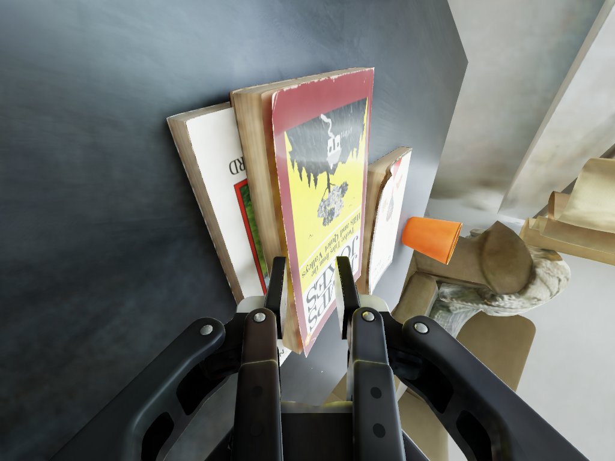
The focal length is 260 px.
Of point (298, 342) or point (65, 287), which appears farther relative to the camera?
point (298, 342)

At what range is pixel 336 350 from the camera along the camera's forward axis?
36.3 cm

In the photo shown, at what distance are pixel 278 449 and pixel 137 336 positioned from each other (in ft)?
0.299

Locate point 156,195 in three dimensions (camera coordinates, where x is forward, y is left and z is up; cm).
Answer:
(10.5, 6.2, 1.4)

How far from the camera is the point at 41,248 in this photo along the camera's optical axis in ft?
0.269

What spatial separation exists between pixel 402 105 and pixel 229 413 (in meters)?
0.342

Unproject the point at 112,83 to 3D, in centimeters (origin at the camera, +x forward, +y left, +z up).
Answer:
(8.4, 6.4, 4.8)

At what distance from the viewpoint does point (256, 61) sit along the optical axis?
4.87 inches

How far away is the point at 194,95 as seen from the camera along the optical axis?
0.106 m

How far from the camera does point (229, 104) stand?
0.370 ft

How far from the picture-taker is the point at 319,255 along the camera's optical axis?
0.567 feet

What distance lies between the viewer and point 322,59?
161 mm

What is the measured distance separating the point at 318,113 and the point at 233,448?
13.0 cm

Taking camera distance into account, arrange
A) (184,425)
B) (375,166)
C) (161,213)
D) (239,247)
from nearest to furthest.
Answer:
(184,425)
(161,213)
(239,247)
(375,166)

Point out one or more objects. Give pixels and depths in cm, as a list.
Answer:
- orange cup [437,239]: 42.8 cm
- book [201,135]: 9.9 cm

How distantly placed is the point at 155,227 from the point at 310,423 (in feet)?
0.308

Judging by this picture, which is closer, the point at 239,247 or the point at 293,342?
the point at 239,247

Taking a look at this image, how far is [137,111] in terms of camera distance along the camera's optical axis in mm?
91
